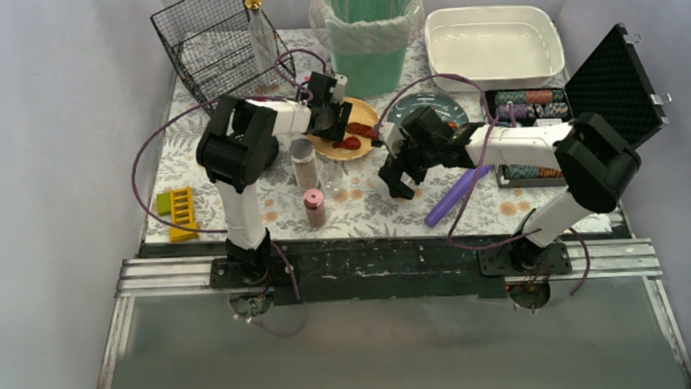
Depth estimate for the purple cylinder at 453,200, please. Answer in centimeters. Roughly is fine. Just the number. 106
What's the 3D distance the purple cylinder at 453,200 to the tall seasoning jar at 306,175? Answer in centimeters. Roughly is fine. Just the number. 35
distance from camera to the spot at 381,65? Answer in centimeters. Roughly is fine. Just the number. 114
